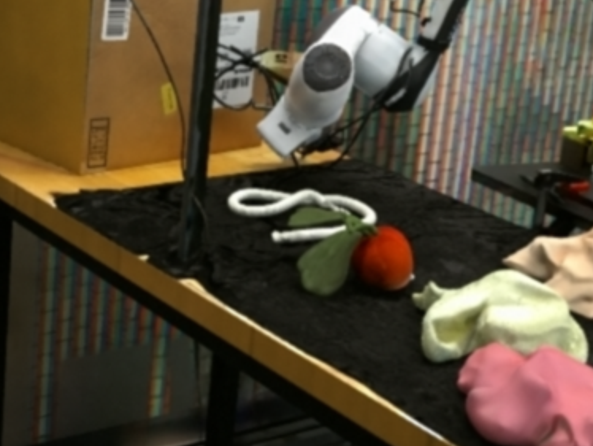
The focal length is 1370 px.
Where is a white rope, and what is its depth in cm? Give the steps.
Location: (330, 202)
Opposite edges: (228, 201), (369, 208)
Size in the image = √((369 - 228)² + (208 - 201)²) = 141 px
True size ≈ 20.1 cm
Distance = focal length · true size / size in the image = 1370 · 20.1 / 141 = 195.3 cm
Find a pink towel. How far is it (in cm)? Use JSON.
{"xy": [514, 392], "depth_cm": 130.7}
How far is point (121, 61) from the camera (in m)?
2.05
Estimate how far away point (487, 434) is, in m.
1.30
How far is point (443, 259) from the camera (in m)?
1.82
